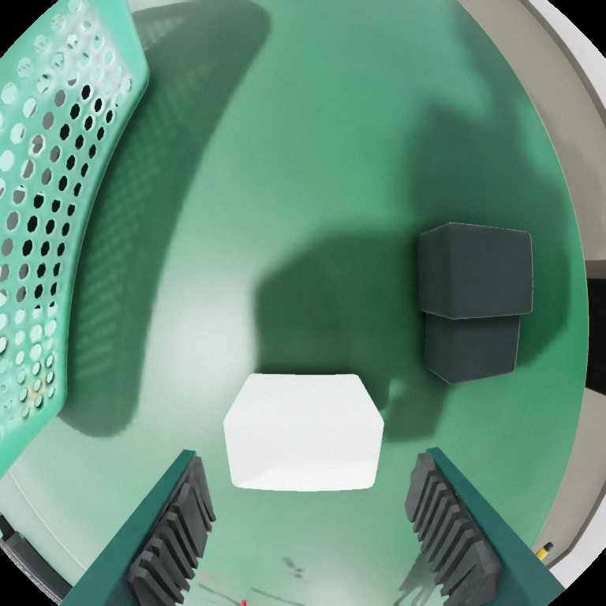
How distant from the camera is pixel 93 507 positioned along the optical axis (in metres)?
0.129

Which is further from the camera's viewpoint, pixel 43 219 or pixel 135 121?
pixel 135 121

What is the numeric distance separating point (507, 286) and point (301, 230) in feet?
0.293

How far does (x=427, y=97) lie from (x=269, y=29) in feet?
0.342

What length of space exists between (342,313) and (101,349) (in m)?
0.130

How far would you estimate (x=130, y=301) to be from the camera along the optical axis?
115 millimetres

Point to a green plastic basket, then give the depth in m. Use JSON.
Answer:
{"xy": [40, 332], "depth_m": 0.087}

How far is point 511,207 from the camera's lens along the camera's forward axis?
111mm

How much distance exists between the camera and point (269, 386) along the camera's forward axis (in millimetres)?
101

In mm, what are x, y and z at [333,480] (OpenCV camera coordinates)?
(10, 59, 75)

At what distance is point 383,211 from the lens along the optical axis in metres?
0.112

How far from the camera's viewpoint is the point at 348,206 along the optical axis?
11.2cm

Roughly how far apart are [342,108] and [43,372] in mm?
206

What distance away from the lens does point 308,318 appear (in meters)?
0.116

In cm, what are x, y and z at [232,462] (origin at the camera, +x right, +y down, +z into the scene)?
(-2.3, 5.2, 7.5)

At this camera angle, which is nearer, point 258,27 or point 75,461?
point 258,27

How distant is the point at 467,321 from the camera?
8.9cm
